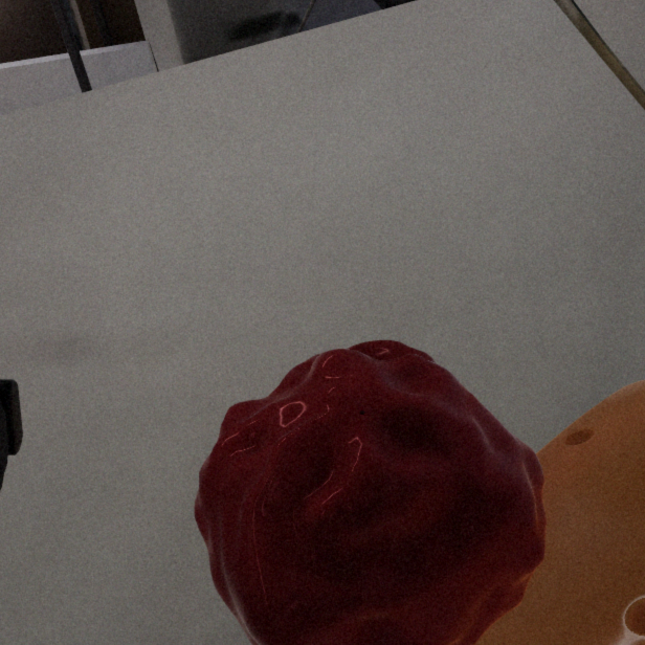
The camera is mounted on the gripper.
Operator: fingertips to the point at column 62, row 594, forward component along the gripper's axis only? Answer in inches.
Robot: 9.5 in
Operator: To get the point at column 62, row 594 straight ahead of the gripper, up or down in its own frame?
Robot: Down
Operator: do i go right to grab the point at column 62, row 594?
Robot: No
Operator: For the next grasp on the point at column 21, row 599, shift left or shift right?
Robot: Left
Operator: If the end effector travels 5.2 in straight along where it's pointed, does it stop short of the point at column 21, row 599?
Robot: Yes
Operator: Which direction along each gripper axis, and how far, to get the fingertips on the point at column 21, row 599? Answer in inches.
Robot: Left 4.7 in; down 9.2 in; forward 9.4 in
